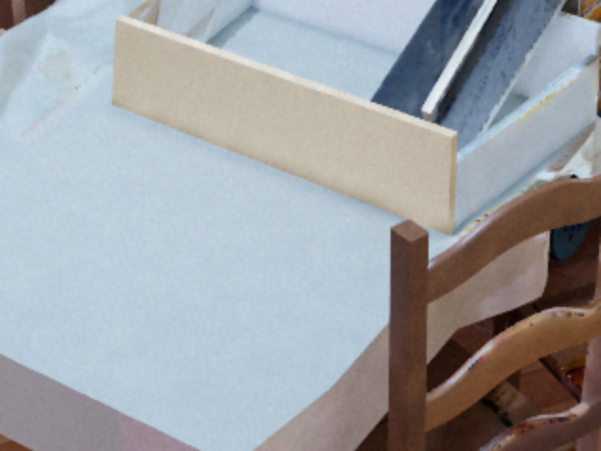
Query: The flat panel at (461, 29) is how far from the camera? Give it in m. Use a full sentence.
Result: Looking through the camera, the flat panel at (461, 29) is about 2.34 m away.
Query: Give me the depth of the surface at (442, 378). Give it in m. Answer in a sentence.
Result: The distance between the camera and the surface at (442, 378) comes out to 2.45 m.
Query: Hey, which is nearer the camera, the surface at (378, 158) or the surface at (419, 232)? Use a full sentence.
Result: Comparing the surface at (378, 158) with the surface at (419, 232), the nearer to the camera is the surface at (419, 232).
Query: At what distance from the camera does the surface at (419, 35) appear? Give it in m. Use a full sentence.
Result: The surface at (419, 35) appears at a camera distance of 2.36 m.
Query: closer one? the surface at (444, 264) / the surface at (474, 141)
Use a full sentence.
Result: From the camera's viewpoint, the closer of the surface at (444, 264) and the surface at (474, 141) is the surface at (444, 264).
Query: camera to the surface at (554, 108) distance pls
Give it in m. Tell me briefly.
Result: The surface at (554, 108) is at a depth of 2.29 m.
